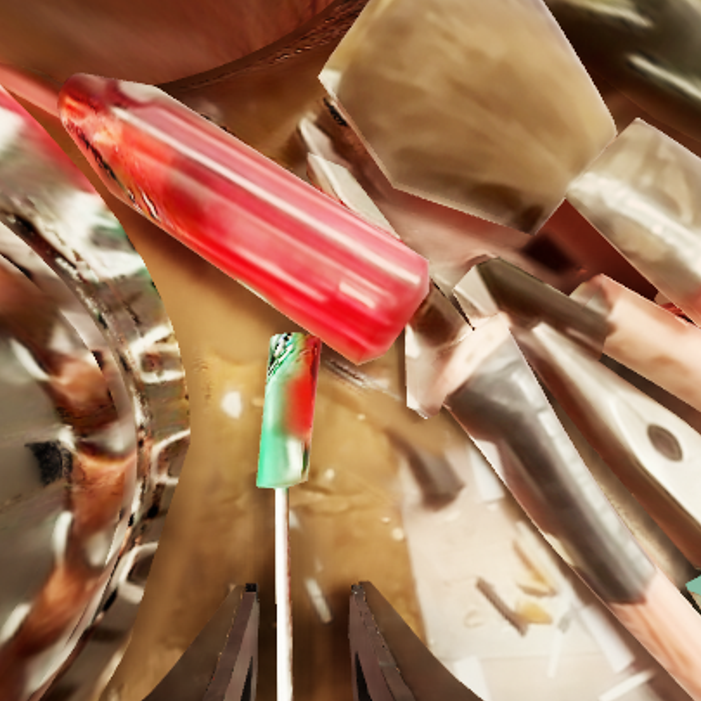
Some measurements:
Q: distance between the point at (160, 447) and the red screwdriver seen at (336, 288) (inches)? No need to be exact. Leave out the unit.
2
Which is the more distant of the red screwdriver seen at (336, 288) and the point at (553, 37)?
point at (553, 37)
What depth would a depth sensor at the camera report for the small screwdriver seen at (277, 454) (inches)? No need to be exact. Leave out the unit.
3
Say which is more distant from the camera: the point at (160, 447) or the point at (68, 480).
point at (160, 447)
